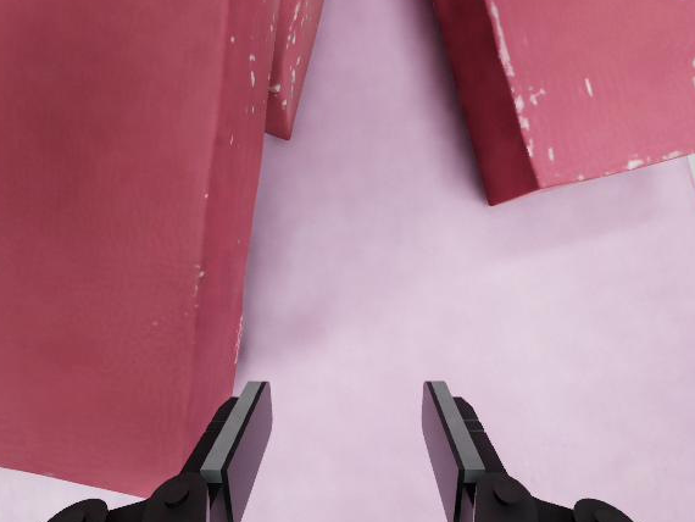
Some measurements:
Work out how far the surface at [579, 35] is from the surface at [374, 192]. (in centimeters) It's about 12.6 centimeters.
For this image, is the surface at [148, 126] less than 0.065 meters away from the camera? No.
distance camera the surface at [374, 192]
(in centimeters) Estimated at 20.1 centimeters.
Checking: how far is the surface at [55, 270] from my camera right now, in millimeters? Maybe 126 millimeters.
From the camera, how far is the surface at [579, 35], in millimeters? Somewhere near 146 millimeters.
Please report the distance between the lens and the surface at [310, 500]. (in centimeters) Approximately 20.1 centimeters.
